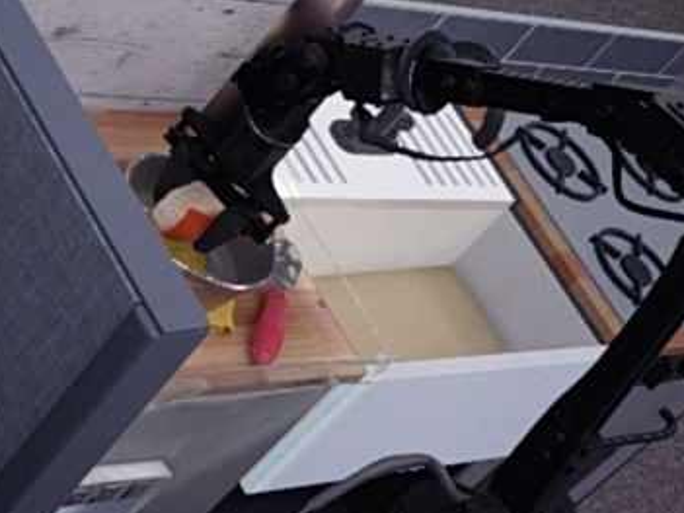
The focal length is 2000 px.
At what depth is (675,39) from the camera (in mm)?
1932

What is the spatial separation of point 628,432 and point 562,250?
0.964ft

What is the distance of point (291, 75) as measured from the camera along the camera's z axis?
3.973ft

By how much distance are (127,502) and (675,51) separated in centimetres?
81.3

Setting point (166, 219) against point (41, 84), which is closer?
point (41, 84)

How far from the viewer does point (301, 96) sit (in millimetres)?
1230

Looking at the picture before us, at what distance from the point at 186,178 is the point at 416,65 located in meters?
0.211

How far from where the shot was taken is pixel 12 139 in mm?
956

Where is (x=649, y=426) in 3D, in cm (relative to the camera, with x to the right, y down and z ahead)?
(29.8, 16.4, 196.9)

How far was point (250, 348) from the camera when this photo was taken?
1359mm

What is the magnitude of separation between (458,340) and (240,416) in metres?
0.364

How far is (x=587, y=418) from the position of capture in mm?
1113

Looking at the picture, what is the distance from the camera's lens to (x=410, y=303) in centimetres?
170.8

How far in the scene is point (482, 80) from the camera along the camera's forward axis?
3.745 feet

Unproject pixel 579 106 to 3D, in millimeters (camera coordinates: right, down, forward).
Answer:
(130, -83, 1109)
